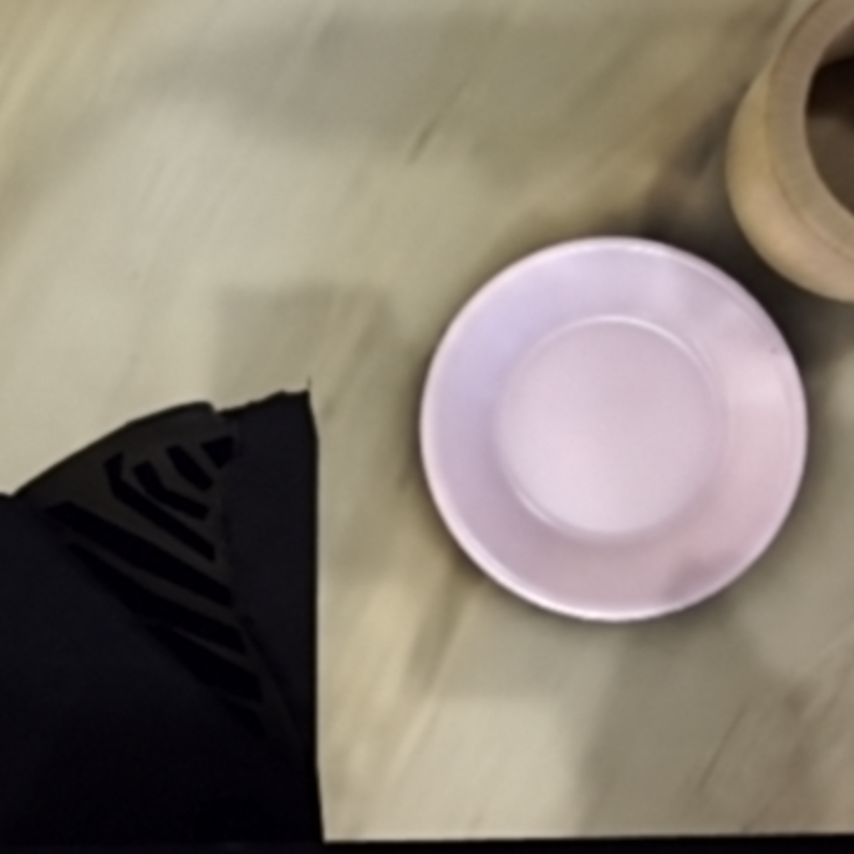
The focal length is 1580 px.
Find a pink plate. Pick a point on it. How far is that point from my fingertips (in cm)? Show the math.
Where the fingertips would meet: pixel (682, 380), depth ≈ 20.3 cm
Pink plate: pixel (612, 439), depth ≈ 33.5 cm
Forward = object depth - fingertip depth = 33.5 - 20.3 = 13.2 cm
Right of the fingertips ≈ 1.0 cm
Down from the fingertips ≈ 1.5 cm
Straight-line distance = sqrt(forward^2 + right^2 + down^2) = sqrt(13.2^2 + 1.0^2 + 1.5^2) = 13.3 cm
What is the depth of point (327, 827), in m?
0.342
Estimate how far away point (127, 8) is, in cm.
35.1
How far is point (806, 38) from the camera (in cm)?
28.1
